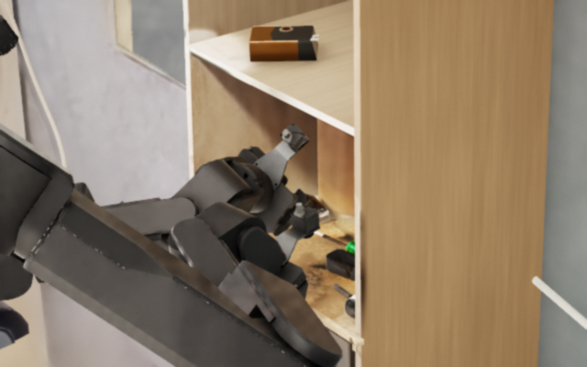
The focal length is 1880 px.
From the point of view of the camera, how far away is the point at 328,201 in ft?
8.92

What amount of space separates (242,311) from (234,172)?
18.89 inches

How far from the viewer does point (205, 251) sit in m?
2.10

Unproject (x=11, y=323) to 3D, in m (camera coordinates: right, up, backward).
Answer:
(-0.407, -0.202, -2.703)

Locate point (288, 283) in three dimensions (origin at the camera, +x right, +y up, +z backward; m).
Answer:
(-0.006, -0.110, -2.050)

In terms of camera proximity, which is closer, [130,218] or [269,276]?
[269,276]

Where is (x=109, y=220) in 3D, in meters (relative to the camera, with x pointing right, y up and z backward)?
(-0.186, -0.038, -1.896)

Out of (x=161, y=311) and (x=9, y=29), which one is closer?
(x=161, y=311)

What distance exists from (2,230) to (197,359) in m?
0.24

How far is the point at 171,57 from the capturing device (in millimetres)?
3127

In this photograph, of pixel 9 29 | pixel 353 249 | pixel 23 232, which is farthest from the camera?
pixel 353 249

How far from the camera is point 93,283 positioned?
1.87 metres

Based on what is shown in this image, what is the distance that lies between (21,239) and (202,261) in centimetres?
27.9

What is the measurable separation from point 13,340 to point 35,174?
92.2 centimetres

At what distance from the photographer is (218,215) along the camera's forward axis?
2.17 metres

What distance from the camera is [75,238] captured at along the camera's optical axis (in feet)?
6.08

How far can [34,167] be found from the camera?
1.86 metres

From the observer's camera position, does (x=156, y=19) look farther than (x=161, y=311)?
Yes

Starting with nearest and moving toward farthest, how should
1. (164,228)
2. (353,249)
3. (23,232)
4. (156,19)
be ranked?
(23,232) → (164,228) → (353,249) → (156,19)

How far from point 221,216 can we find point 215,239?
0.208ft

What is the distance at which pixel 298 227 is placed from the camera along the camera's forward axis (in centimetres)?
227.0

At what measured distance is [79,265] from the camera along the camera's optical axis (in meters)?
1.86

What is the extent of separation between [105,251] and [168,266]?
0.07 m
